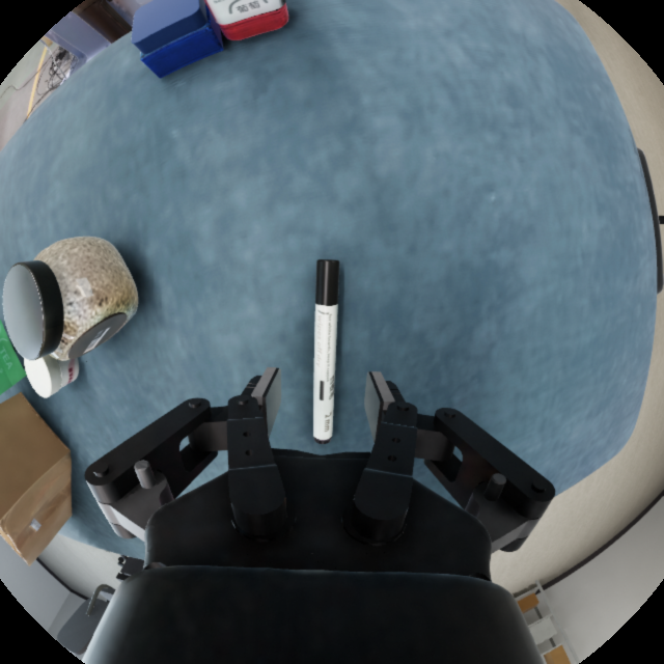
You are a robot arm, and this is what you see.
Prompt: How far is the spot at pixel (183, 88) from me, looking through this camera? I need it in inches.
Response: The spot at pixel (183, 88) sits about 6.2 in away.

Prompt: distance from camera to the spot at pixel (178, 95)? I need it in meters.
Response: Depth: 0.160 m.

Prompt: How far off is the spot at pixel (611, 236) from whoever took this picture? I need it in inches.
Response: The camera is 7.5 in from the spot at pixel (611, 236).

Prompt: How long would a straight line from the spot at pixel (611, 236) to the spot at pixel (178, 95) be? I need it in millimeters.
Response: I get 448 mm.

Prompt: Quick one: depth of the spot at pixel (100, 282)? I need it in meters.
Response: It's 0.143 m away.

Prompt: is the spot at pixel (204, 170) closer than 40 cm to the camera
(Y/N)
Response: Y

